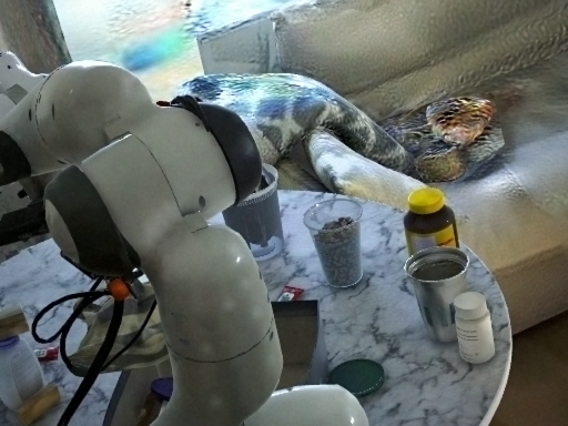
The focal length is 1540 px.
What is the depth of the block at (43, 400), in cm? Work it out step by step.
Real size: about 7.7 cm
Edge pixels: (19, 420), (57, 389)
Size in the image = sqrt((57 - 19)^2 + (420 - 389)^2) = 49 px
Depth = focal length * real size / size in the image = 1540 * 7.7 / 49 = 242.0 cm
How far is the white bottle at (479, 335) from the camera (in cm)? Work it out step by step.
Real size: about 5.0 cm
Edge pixels: (458, 339), (492, 334)
Size in the image = sqrt((492 - 458)^2 + (339 - 334)^2) = 34 px
Depth = focal length * real size / size in the image = 1540 * 5.0 / 34 = 226.5 cm
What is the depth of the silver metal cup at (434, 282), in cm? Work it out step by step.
Real size: about 13.4 cm
Edge pixels: (428, 333), (439, 246)
Size in the image = sqrt((439 - 428)^2 + (333 - 246)^2) = 88 px
Depth = focal length * real size / size in the image = 1540 * 13.4 / 88 = 234.5 cm
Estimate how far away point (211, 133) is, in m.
1.47
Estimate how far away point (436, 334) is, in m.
2.33
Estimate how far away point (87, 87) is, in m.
1.49
